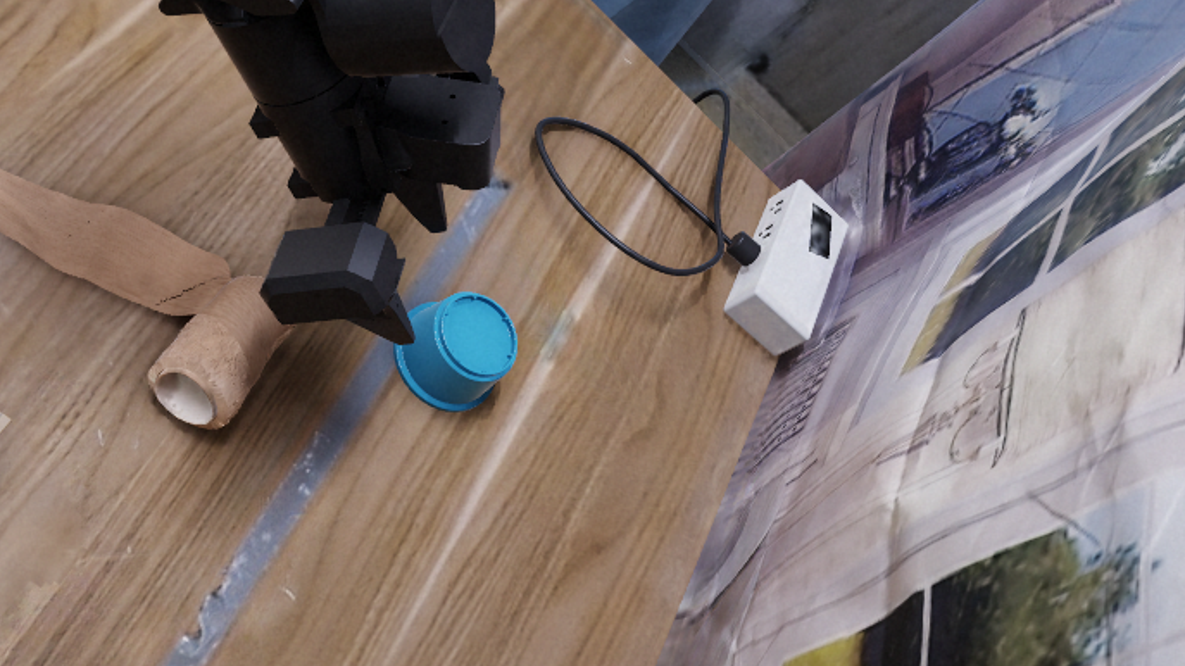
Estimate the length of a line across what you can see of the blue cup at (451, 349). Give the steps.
Real size ≈ 7.9 cm
Endpoints: (410, 391), (498, 303)
Size in the image = √((498 - 410)² + (391 - 303)²) = 124 px
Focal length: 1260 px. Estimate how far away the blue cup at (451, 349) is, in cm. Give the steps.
Distance from the camera = focal length × real size / size in the image = 1260 × 7.9 / 124 = 80.3 cm
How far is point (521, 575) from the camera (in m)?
0.811
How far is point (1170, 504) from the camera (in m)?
0.493
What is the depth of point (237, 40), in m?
0.580
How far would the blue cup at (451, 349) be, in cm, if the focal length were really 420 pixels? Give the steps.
Distance from the camera = focal length × real size / size in the image = 420 × 7.9 / 124 = 26.8 cm
